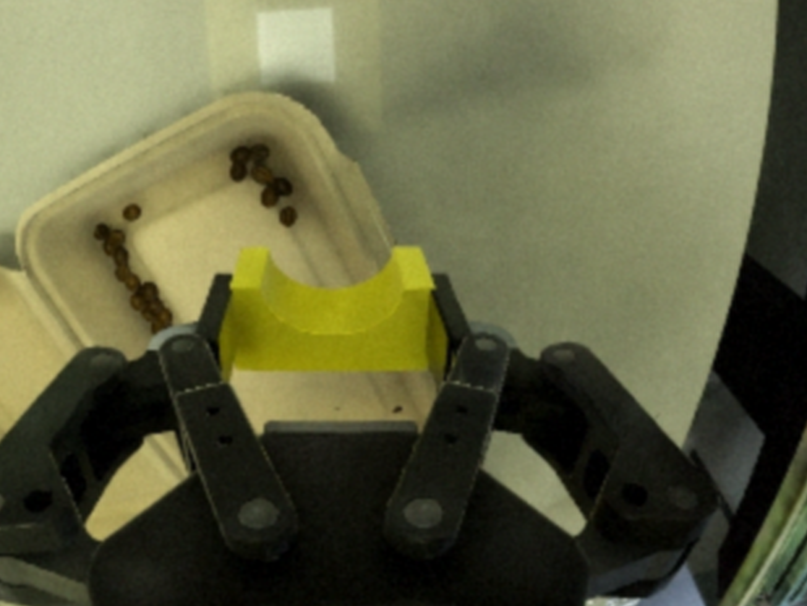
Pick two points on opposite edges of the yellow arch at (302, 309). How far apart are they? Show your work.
Real size ≈ 5.6 cm
Endpoints: (235, 309), (427, 309)
Size in the image = 427 − 235 = 192 px
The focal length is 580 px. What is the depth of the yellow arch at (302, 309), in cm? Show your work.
Distance = focal length × real size / size in the image = 580 × 5.6 / 192 = 16.9 cm
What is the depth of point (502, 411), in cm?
13.3
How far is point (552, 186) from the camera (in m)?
0.269
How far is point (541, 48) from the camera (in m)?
0.243
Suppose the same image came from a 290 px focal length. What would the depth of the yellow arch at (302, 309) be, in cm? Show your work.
Distance = focal length × real size / size in the image = 290 × 5.6 / 192 = 8.5 cm
